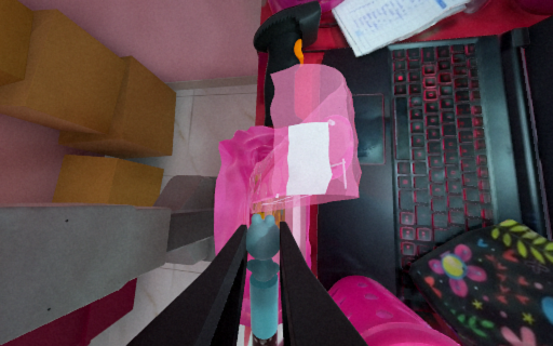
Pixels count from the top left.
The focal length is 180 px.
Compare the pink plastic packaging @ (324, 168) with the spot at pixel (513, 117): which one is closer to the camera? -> the pink plastic packaging @ (324, 168)
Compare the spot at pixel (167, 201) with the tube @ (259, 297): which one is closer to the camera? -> the tube @ (259, 297)
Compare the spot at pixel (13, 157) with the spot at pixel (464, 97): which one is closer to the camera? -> the spot at pixel (464, 97)
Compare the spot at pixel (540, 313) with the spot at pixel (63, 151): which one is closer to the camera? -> the spot at pixel (540, 313)
